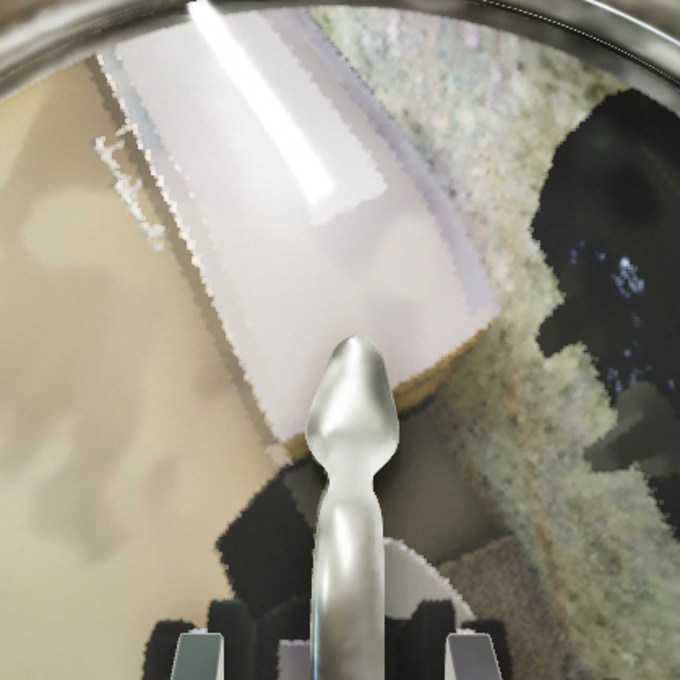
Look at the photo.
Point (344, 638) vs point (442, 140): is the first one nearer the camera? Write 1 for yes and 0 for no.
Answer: 1
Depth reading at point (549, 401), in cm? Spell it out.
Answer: twenty-one centimetres
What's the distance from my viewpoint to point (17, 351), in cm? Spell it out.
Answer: twenty-one centimetres
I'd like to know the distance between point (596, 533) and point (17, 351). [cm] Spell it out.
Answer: eleven centimetres
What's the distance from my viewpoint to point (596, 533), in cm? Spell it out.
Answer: twenty centimetres
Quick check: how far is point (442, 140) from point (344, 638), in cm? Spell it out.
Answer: ten centimetres
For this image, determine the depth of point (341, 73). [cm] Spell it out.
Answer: twenty-two centimetres
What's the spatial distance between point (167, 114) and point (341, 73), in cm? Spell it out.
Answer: four centimetres
